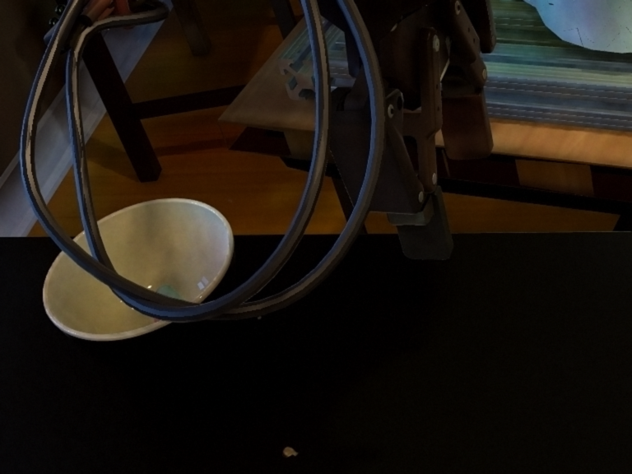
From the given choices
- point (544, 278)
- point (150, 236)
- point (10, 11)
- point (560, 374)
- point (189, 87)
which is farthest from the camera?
point (189, 87)

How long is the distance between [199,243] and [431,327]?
0.497ft

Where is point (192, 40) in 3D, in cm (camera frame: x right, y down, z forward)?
(-24.9, -39.5, 246.1)

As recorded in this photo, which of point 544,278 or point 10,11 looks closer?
point 544,278

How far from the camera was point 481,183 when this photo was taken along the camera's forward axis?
87.4 centimetres

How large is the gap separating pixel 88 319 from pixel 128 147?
1447 millimetres

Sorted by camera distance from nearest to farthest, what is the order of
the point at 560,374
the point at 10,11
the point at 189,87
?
the point at 560,374, the point at 10,11, the point at 189,87

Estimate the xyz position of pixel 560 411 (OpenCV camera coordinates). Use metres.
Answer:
(0.125, 0.089, 0.622)

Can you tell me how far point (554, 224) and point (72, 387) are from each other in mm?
1213

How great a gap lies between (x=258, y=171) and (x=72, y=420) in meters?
1.438

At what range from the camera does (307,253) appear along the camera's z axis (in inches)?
30.25

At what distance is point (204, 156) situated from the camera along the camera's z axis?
221.0 cm

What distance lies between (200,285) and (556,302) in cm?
21.5

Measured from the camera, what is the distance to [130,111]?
6.904 feet

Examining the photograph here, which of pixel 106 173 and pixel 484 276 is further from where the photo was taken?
pixel 106 173

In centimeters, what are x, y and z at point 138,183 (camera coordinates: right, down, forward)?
(-31.9, -9.6, 220.1)

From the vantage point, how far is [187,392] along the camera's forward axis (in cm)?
70.4

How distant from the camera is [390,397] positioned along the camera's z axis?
2.166ft

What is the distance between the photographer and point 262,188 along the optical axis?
2093 mm

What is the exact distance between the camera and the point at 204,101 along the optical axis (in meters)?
2.072

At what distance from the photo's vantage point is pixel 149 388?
2.344 feet

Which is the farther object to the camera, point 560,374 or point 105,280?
point 560,374

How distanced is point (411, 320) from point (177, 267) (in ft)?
0.502
